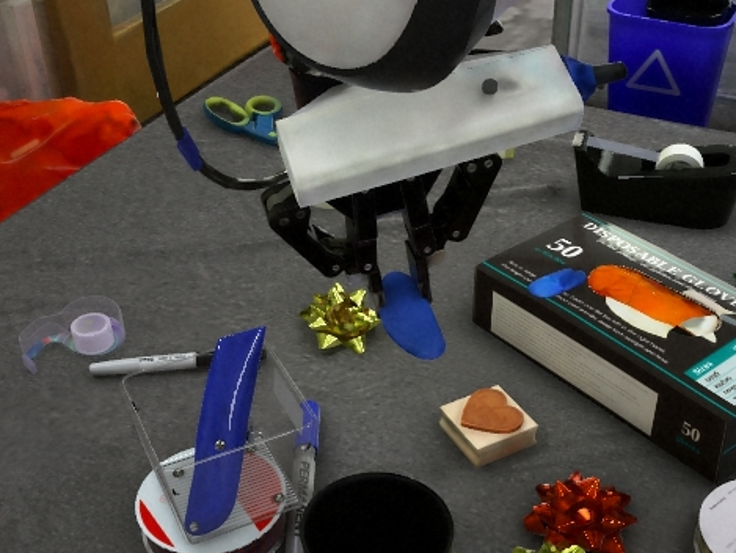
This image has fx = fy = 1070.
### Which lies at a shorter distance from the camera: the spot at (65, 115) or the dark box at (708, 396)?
the dark box at (708, 396)

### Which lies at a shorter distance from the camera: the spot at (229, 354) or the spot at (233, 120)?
the spot at (229, 354)

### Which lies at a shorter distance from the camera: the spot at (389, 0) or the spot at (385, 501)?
the spot at (389, 0)

